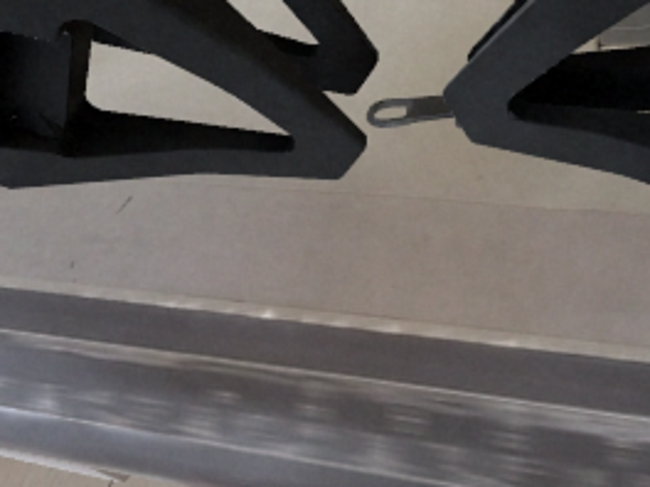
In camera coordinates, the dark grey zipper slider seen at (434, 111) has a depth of 4.6 inches.
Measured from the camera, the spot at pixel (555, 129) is 3.8 inches away.
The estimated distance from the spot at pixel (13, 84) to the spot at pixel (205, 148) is 1.4 inches.
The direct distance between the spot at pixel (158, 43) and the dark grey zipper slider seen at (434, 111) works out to 2.4 inches.
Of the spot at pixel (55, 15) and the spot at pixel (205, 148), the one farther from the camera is the spot at pixel (205, 148).
